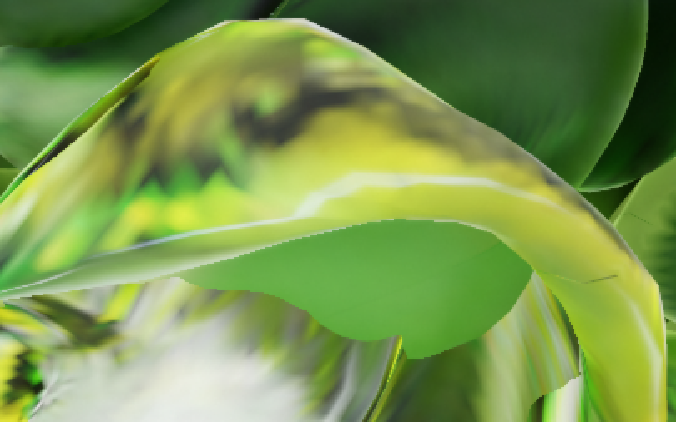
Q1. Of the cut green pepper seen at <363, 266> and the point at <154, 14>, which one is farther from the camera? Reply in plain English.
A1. That's the point at <154, 14>.

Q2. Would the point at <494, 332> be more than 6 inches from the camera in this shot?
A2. No

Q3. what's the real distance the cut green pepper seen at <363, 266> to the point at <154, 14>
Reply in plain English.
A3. The distance is about 2.4 inches.

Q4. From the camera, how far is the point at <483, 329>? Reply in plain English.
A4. Depth: 2.9 inches.

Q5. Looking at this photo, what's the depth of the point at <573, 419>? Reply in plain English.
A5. Maybe 2.5 inches.

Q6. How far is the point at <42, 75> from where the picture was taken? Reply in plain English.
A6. Looks like 3.9 inches.

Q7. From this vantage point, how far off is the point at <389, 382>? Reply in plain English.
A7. About 3.0 inches.

